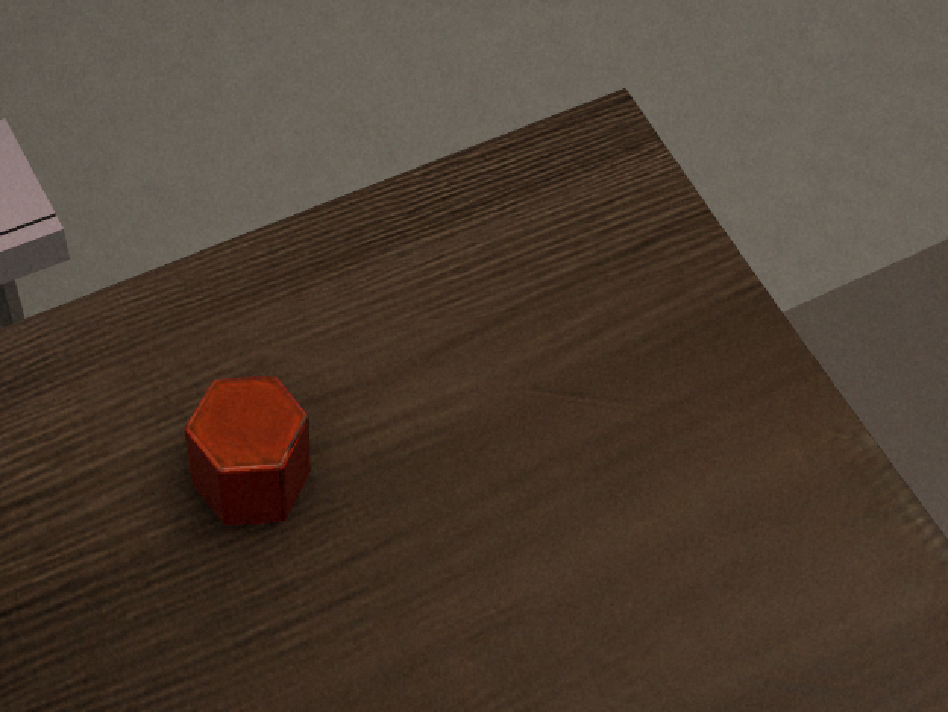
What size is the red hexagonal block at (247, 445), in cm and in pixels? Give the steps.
Real size: about 5.2 cm
Opposite edges: (243, 378), (252, 523)
Size in pixels = sqrt((252 - 243)^2 + (523 - 378)^2) = 145 px
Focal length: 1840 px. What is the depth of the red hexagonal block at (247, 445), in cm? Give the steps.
Distance = focal length * real size / size in pixels = 1840 * 5.2 / 145 = 66.0 cm
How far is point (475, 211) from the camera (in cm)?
73.0
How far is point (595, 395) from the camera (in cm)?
69.3
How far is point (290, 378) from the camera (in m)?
0.683
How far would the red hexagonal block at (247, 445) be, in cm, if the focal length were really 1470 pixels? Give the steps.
Distance = focal length * real size / size in pixels = 1470 * 5.2 / 145 = 52.7 cm
